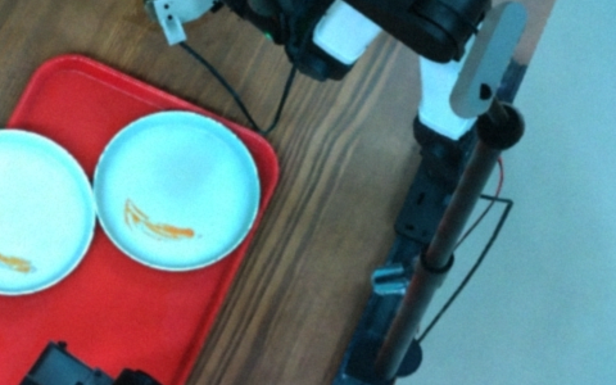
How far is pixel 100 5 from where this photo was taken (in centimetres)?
248.8

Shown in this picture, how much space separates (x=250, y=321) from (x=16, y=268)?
0.263m

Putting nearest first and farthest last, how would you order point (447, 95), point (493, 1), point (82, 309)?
point (447, 95)
point (82, 309)
point (493, 1)

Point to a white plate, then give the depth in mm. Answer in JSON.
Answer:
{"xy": [157, 216], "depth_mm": 2415}

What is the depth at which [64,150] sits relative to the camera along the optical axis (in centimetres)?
240.0

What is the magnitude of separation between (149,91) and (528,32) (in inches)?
17.62

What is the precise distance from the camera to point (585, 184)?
326.6cm

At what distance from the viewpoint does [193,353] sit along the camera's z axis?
2361 mm

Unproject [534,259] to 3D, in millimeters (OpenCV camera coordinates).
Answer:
(336, 100, 3224)

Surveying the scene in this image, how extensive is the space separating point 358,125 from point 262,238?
0.175 m

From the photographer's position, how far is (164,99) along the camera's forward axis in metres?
2.446

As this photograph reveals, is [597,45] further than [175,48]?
Yes

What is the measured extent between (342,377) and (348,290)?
10.6cm

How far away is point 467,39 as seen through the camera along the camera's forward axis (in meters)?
2.125

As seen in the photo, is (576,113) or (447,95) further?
(576,113)

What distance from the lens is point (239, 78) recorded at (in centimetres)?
247.8

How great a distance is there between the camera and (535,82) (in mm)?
3307

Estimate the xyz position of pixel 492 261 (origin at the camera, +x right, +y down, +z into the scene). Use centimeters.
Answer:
(27.3, 10.2, 321.8)
